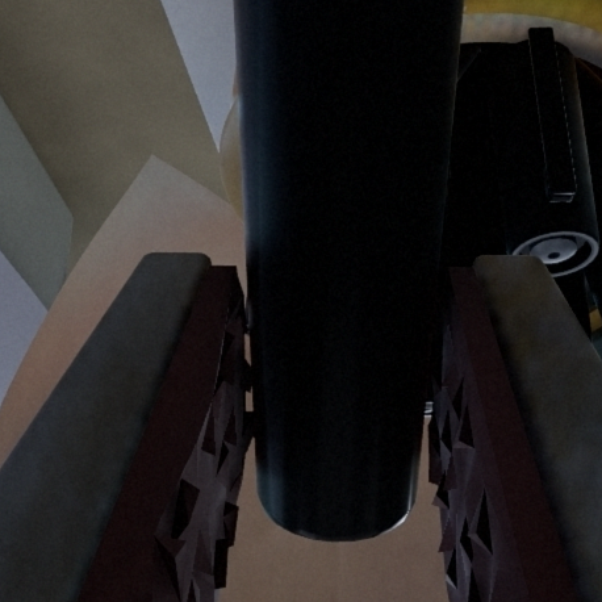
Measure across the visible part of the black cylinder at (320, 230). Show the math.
Real size ≈ 1.4 cm
Opposite edges: (244, 230), (442, 230)
Size in the image = 442 - 244 = 198 px
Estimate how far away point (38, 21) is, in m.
1.23
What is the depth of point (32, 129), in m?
1.45
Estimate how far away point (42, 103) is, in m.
1.39
